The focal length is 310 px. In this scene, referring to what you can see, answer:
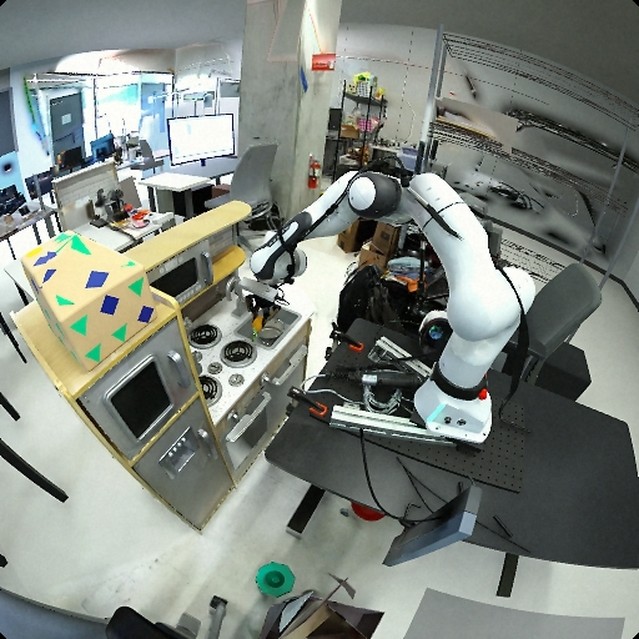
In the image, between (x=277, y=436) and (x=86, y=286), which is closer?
(x=86, y=286)

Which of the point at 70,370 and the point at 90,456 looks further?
the point at 90,456

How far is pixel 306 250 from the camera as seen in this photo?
2967 mm

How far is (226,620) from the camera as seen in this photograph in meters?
0.73

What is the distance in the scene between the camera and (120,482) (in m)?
1.10

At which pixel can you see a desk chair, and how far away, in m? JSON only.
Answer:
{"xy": [245, 189], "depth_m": 2.538}

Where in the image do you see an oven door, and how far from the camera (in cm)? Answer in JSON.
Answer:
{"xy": [251, 431], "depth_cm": 116.1}

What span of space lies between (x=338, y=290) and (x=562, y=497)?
2110mm

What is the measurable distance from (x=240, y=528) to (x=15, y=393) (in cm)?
173.0

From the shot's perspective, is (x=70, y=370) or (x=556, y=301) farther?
(x=556, y=301)

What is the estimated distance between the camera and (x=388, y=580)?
0.92m

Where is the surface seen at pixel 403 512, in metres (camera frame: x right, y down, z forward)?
(0.184, 0.421, 0.565)

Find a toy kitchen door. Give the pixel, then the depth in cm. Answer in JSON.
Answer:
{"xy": [137, 397], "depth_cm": 52.0}

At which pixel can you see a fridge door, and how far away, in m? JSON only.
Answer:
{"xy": [176, 457], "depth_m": 0.763}

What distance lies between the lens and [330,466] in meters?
0.65

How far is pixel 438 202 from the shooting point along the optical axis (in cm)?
52.7

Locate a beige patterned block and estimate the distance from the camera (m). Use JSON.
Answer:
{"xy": [82, 297], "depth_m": 0.368}

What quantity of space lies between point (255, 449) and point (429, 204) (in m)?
1.18

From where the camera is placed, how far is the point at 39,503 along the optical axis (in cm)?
86.5

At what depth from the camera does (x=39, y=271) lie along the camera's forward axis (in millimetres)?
322

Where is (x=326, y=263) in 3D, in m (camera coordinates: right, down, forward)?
(0.063, -0.508, 2.788)

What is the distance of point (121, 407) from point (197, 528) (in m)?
0.85
